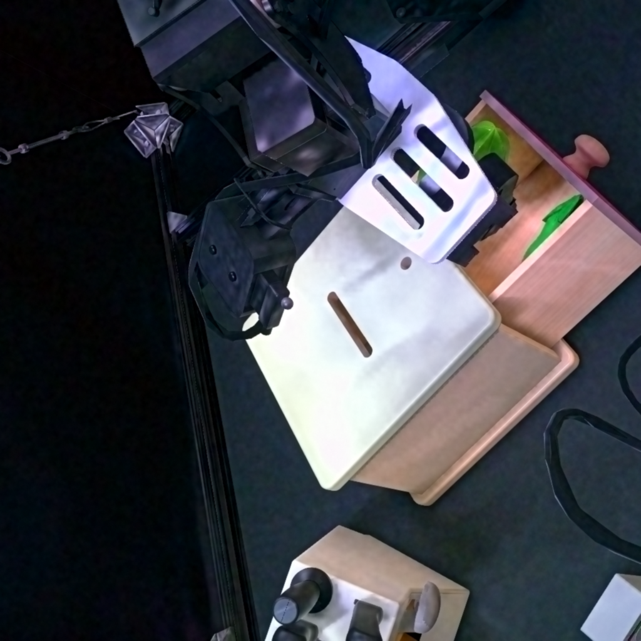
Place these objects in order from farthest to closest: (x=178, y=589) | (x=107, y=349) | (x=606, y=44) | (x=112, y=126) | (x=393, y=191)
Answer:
(x=112, y=126) → (x=107, y=349) → (x=178, y=589) → (x=606, y=44) → (x=393, y=191)

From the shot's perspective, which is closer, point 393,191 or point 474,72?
point 393,191

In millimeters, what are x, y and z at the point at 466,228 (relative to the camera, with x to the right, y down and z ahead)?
(63, -40, 348)

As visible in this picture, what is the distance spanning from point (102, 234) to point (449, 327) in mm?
450

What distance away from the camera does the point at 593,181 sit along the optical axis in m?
0.544

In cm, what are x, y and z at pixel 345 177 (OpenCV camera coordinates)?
(1.2, -6.7, 37.7)

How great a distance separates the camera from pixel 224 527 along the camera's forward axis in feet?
2.190

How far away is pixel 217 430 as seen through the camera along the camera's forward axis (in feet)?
2.392

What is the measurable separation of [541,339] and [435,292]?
0.087 m

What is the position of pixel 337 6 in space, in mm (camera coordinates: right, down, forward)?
(17, -308, 788)

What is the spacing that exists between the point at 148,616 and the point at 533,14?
542 millimetres

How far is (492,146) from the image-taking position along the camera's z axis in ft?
1.413

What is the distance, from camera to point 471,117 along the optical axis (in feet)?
1.653

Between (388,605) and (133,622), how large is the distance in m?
0.239

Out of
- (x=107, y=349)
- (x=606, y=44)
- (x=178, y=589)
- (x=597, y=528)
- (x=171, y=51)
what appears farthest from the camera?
(x=107, y=349)

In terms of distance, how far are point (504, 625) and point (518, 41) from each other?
425mm

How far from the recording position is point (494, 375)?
48.7 centimetres

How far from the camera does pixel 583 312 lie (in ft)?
1.648

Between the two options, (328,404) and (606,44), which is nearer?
(328,404)

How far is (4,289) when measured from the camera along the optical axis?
659mm

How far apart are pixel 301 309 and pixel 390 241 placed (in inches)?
3.15

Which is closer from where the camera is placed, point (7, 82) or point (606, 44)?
point (606, 44)

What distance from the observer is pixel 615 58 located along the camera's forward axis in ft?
1.831
